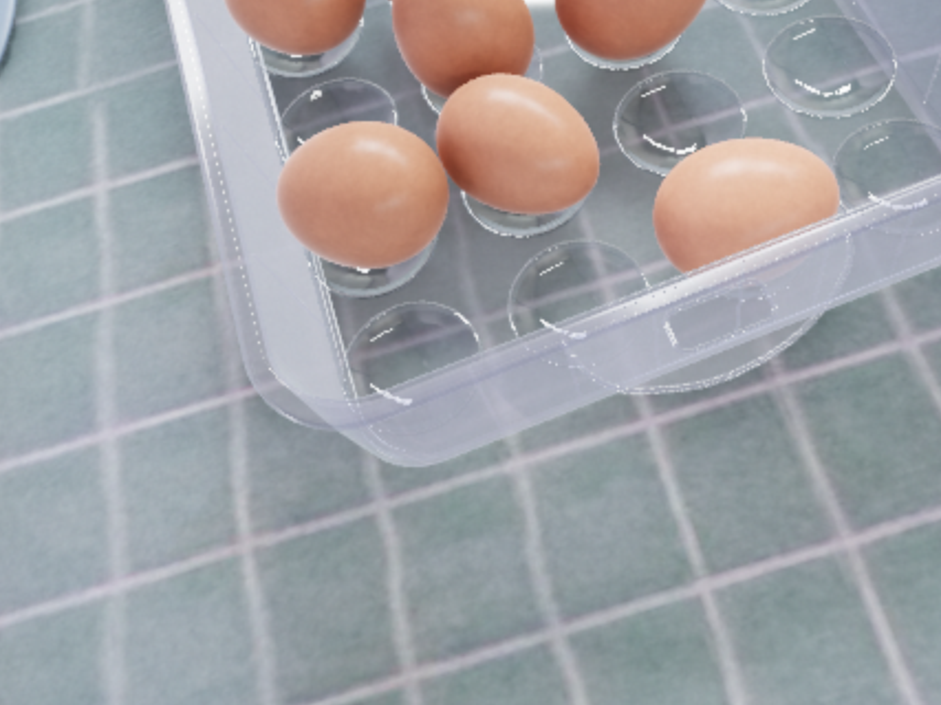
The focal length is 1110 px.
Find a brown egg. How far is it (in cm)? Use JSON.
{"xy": [375, 205], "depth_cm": 30.8}
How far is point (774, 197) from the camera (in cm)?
29.6
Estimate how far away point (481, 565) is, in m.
0.299
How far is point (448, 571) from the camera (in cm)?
29.9
